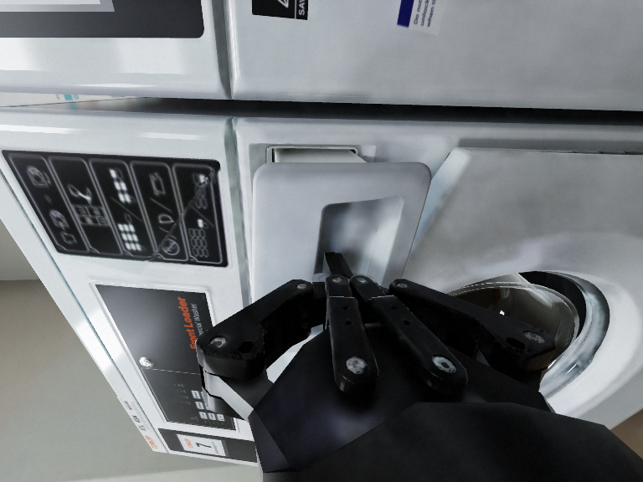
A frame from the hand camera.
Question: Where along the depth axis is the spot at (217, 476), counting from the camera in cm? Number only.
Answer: 61.1

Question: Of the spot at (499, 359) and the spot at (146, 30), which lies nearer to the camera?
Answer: spot at (499, 359)

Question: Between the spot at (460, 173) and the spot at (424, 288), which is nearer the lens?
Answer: spot at (424, 288)

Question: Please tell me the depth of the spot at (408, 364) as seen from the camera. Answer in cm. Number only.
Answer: 8.1

